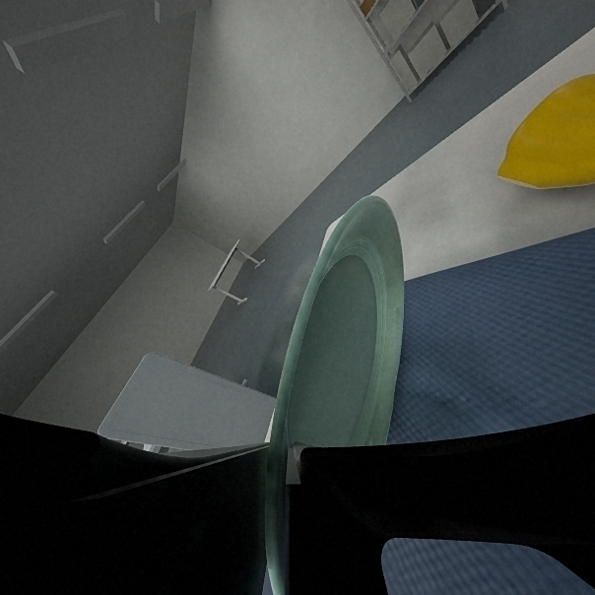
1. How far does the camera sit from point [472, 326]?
It's 16.8 centimetres away.
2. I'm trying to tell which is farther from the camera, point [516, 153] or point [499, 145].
Point [499, 145], it's more distant.
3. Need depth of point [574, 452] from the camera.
About 1.1 centimetres from the camera.
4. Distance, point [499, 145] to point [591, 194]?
Close to 16.7 centimetres.
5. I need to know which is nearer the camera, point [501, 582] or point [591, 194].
I'd say point [501, 582].
